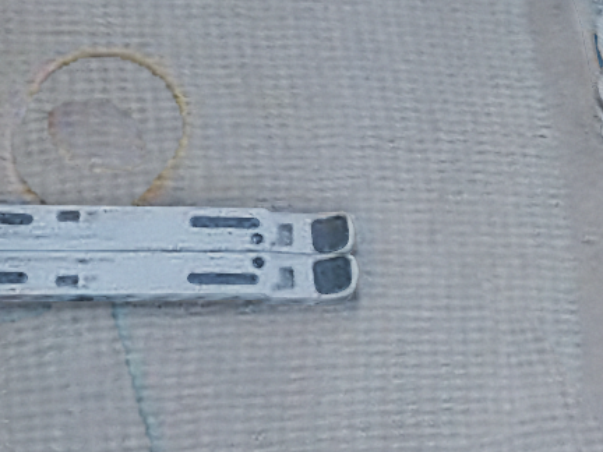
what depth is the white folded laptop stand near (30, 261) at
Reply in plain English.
Estimated at 71.9 cm.
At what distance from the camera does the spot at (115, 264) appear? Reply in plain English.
Looks like 72.8 cm.
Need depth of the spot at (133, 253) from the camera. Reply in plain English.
Roughly 73.4 cm from the viewpoint.
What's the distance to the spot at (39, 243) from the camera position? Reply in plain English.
I'd estimate 72.4 cm.
